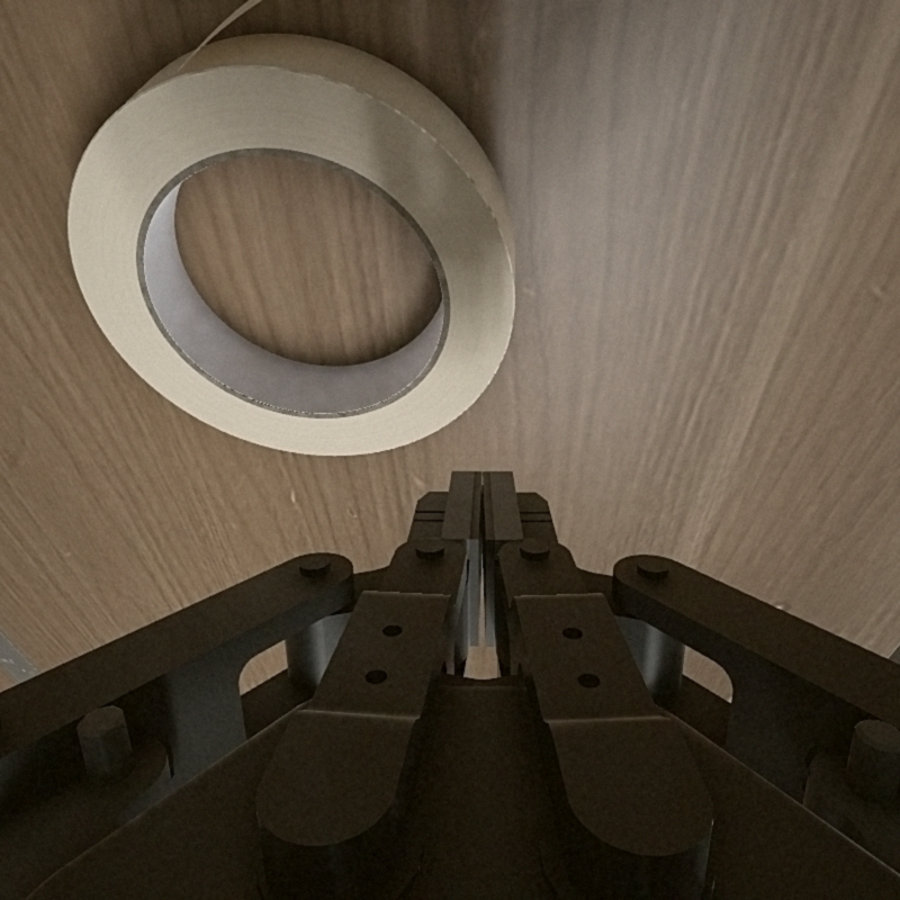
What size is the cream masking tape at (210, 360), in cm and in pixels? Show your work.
Real size ≈ 11.3 cm
Edges: (140, 87), (464, 411)
Apparent size = √((464 - 140)² + (411 - 87)²) = 458 px
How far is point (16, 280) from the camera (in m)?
0.216
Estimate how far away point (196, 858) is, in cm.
6.4
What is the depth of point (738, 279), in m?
0.201
